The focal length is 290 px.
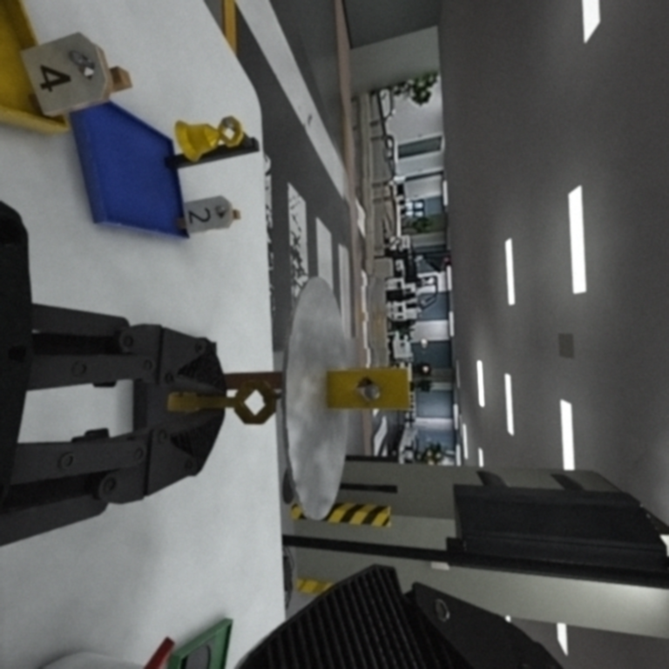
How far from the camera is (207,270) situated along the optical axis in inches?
17.22

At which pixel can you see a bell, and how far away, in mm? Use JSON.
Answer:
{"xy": [208, 135], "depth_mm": 300}

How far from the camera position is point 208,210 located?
340 millimetres

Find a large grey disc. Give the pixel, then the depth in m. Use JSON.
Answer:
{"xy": [314, 429], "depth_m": 0.189}

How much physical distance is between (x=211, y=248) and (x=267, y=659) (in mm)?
469

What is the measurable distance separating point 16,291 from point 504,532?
5.351 ft

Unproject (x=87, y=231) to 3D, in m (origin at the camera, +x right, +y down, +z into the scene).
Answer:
(-0.230, -0.096, 0.268)

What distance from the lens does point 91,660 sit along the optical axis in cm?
22.5

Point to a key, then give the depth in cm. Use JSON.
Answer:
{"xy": [197, 403], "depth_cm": 18.3}

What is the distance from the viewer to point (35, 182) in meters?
0.23

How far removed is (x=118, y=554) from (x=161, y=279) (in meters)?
0.29

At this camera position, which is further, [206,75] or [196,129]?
[206,75]

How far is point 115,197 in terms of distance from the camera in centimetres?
28.9

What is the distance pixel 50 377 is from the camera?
0.245 ft

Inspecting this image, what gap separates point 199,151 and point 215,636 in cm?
60.2

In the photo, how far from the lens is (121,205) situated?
0.29 meters

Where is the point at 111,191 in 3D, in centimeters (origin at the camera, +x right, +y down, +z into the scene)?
(-22.0, -14.2, 28.5)

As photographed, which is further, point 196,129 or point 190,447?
point 196,129

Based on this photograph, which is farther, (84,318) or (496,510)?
(496,510)

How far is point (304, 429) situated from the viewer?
0.17m
